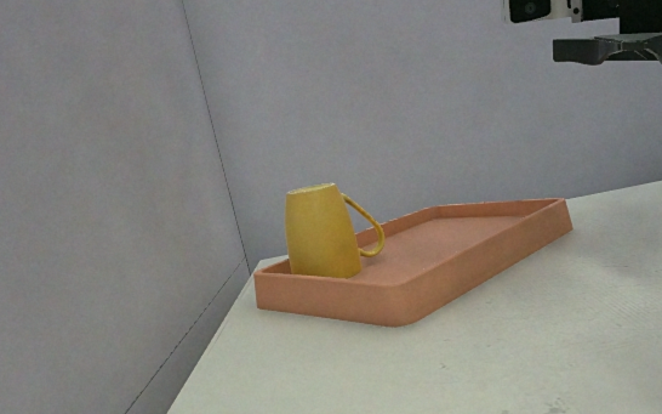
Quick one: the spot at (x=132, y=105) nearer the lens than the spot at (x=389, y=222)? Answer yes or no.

yes

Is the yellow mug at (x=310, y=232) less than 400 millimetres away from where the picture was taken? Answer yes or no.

no

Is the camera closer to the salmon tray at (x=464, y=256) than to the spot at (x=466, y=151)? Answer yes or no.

yes

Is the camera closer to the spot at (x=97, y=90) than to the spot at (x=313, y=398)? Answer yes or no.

no

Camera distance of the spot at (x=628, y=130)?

Roughly 997 millimetres from the viewpoint.

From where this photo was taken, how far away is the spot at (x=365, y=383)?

434 millimetres, roughly.

